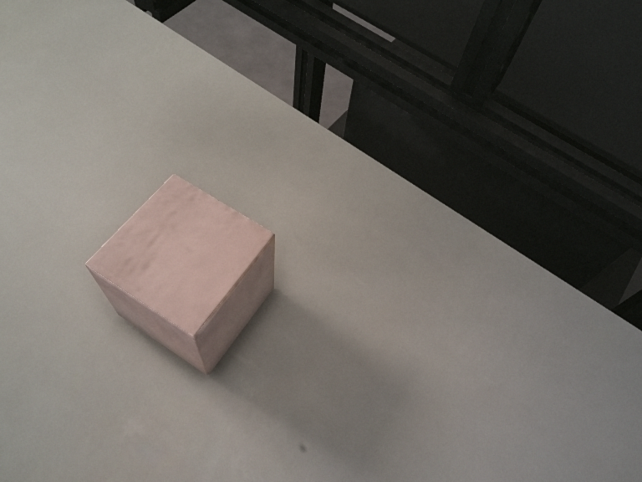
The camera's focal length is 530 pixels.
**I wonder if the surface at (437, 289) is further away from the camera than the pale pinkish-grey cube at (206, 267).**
Yes.

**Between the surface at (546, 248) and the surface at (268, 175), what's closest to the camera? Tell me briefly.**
Should be the surface at (268, 175).

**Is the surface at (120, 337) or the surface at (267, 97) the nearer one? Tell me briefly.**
Going with the surface at (120, 337).

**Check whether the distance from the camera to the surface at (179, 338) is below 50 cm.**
Yes.

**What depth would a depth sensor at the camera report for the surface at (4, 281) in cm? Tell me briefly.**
About 28.7 cm from the camera.

